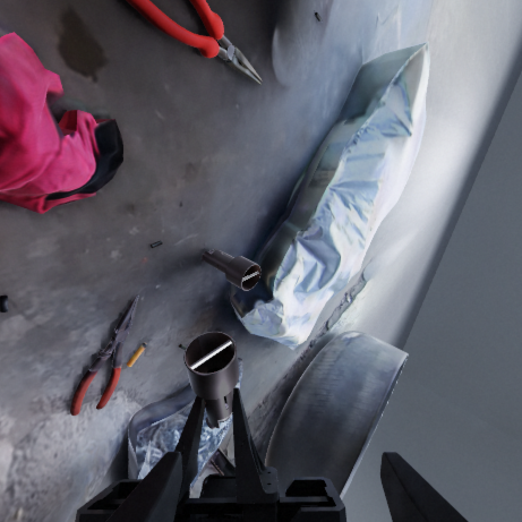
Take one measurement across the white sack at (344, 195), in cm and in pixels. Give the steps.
Physical size ≈ 64.4 cm
Endpoints: (260, 336), (429, 53)
Size in pixels = √((429 - 260)² + (336 - 53)²) = 330 px
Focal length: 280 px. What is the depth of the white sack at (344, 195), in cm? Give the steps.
Distance from the camera = focal length × physical size / size in pixels = 280 × 64.4 / 330 = 54.6 cm
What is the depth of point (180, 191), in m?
0.37
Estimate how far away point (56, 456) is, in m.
0.34
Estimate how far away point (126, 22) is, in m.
0.27
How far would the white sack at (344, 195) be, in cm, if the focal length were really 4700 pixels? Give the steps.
Distance from the camera = focal length × physical size / size in pixels = 4700 × 64.4 / 330 = 917.2 cm
